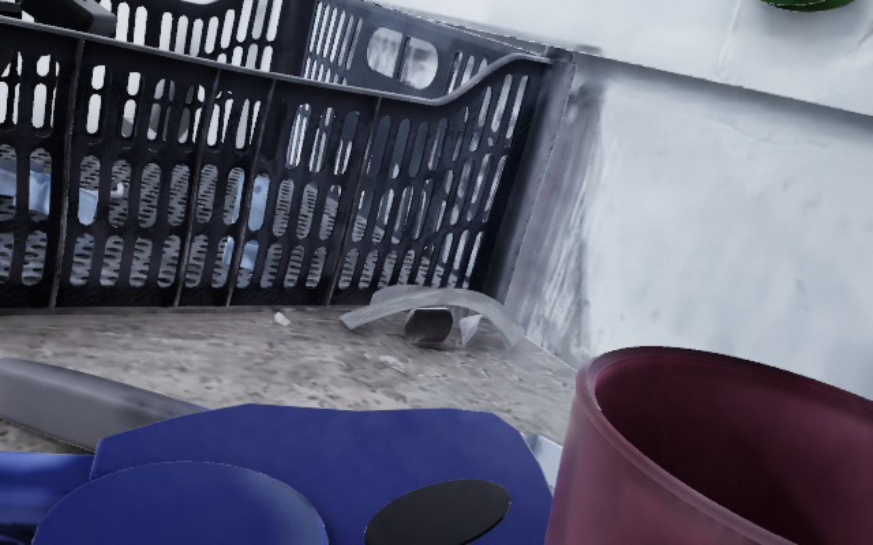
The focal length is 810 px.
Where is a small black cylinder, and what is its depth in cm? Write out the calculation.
Position in the image: (423, 320)
Opposite edges: (405, 324), (452, 324)
Size in pixels = 452 - 405 = 47 px
True size ~ 3.0 cm
Distance = focal length * true size / size in pixels = 810 * 3.0 / 47 = 51.7 cm
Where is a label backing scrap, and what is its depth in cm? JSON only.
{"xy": [506, 326], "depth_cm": 53.5}
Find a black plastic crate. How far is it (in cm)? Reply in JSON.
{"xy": [404, 126], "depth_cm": 70.0}
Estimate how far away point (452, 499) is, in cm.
24.5
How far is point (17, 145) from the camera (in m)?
0.39
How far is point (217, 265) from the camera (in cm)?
53.5
